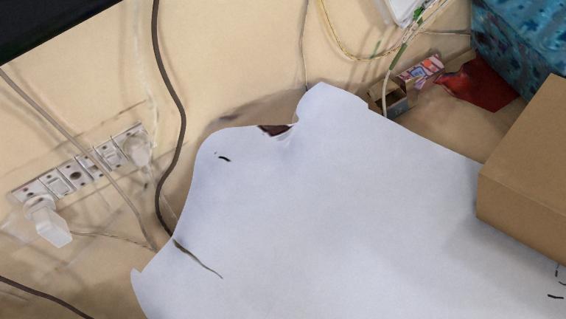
1. Work out whether the white cable near (412, 35) or the dark cable near (153, 14) is the more distant one.
The white cable
2. Checking: how far is the white cable near (412, 35) from the dark cable near (153, 14) (mm)?
Approximately 395 millimeters
